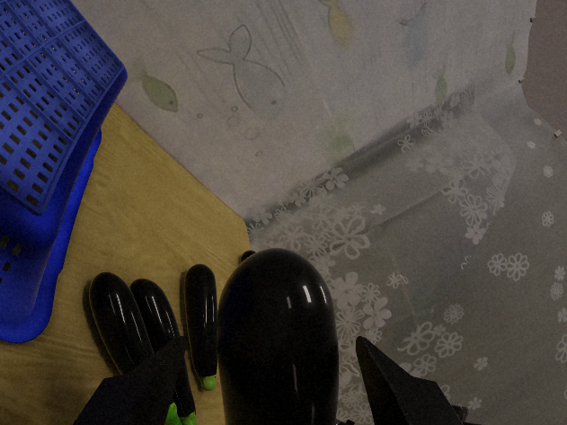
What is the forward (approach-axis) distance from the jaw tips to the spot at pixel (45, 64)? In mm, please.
43 mm from the fingertips.
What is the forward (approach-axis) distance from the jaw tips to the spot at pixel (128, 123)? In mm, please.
276 mm from the fingertips.
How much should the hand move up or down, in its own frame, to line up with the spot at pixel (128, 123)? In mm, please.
It's 111 mm up.
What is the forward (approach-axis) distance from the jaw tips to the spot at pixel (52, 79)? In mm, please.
46 mm from the fingertips.
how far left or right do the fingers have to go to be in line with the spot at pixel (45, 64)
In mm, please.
Close to 143 mm left.
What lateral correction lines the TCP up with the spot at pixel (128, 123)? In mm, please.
It's 218 mm left.
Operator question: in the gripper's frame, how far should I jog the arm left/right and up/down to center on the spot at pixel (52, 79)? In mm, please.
It's 137 mm left and 117 mm up.
